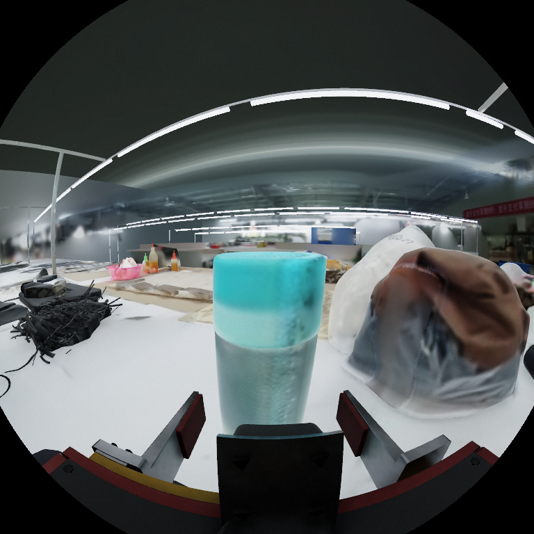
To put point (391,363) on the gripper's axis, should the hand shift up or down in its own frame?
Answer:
down
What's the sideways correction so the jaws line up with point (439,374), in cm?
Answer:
right 19.1 cm
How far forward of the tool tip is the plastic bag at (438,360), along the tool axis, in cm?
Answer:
4.2 cm
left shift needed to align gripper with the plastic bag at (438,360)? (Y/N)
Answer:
N
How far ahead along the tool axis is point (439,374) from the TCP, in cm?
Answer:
4.2 cm
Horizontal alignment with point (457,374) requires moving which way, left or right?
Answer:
right
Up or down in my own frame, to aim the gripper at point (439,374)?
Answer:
down
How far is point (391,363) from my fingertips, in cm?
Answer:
20.4 cm
